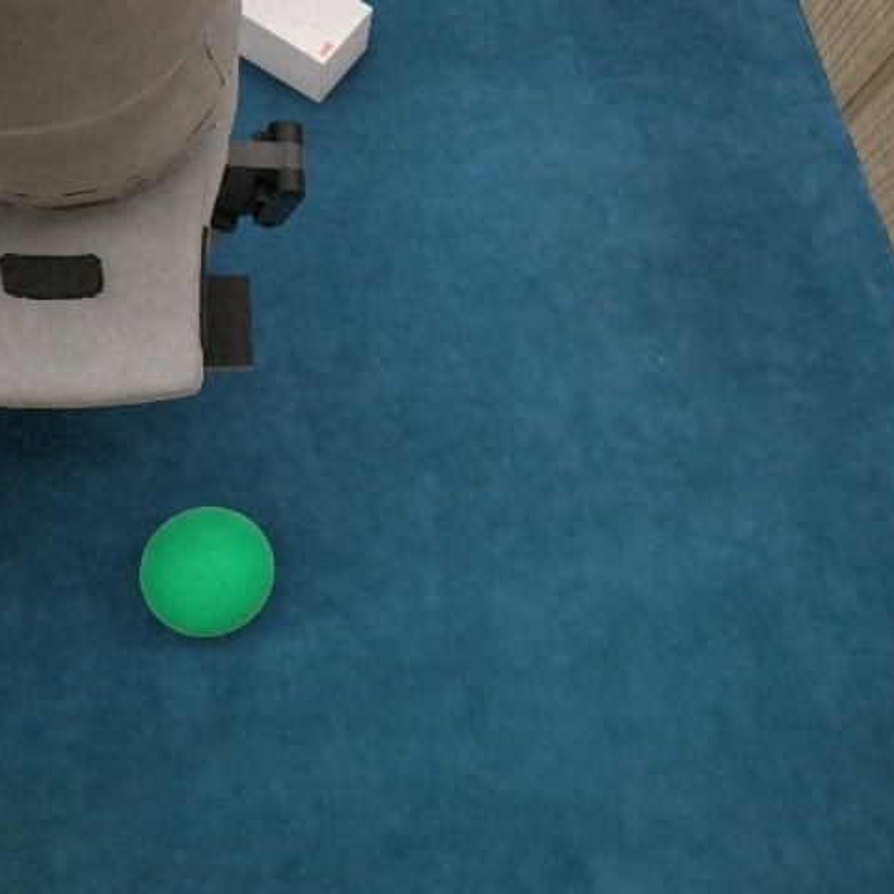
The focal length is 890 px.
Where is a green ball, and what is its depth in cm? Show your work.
Location: (224, 552)
Endpoints: (160, 619), (255, 524)
Span in pixels = sqrt((255 - 160)^2 + (619 - 524)^2) = 134 px
Actual span ≈ 6.1 cm
Depth = focal length * actual span / span in pixels = 890 * 6.1 / 134 = 40.5 cm
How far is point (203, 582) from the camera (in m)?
0.407
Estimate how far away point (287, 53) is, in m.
0.555
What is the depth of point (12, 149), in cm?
16.9
